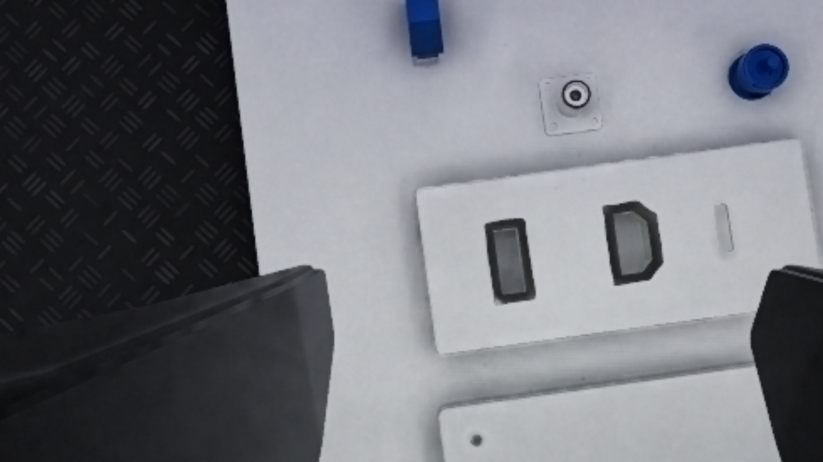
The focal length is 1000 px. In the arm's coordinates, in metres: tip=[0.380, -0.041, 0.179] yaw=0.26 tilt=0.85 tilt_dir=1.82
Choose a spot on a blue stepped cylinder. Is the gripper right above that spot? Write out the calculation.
Blue stepped cylinder: pixel (754, 76)
Going straight down, the gripper lands at: (489, 298)
Offset right in the image ≈ 0.078 m
Offset up in the image ≈ 0.065 m
Image right, in the arm's axes = (cos(yaw), sin(yaw)) = (cos(0.26), sin(0.26)) = (0.966, 0.257)
Image up, in the arm's axes = (-sin(yaw), cos(yaw)) = (-0.257, 0.966)
Move = offset right × image right + offset up × image up = 0.078 × (0.966, 0.257) + 0.065 × (-0.257, 0.966) = (0.059, 0.083) m
Target = tip + move = (0.380, -0.041) + (0.059, 0.083) = (0.439, 0.042) m
Length of the move = √(0.059² + 0.083²) = 0.102 m
Lined up (within 0.02 m)? 0.102 ≥ 0.02, so no
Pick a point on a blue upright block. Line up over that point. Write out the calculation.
Blue upright block: pixel (417, 10)
Going straight down, the gripper lands at: (489, 298)
Offset right in the image ≈ -0.021 m
Offset up in the image ≈ 0.081 m
Image right, in the arm's axes = (cos(yaw), sin(yaw)) = (cos(0.26), sin(0.26)) = (0.966, 0.257)
Image up, in the arm's axes = (-sin(yaw), cos(yaw)) = (-0.257, 0.966)
Move = offset right × image right + offset up × image up = -0.021 × (0.966, 0.257) + 0.081 × (-0.257, 0.966) = (-0.041, 0.073) m
Target = tip + move = (0.380, -0.041) + (-0.041, 0.073) = (0.339, 0.032) m
Length of the move = √((-0.041)² + 0.073²) = 0.084 m
Lined up before moving (within 0.02 m)? 0.084 ≥ 0.02, so no
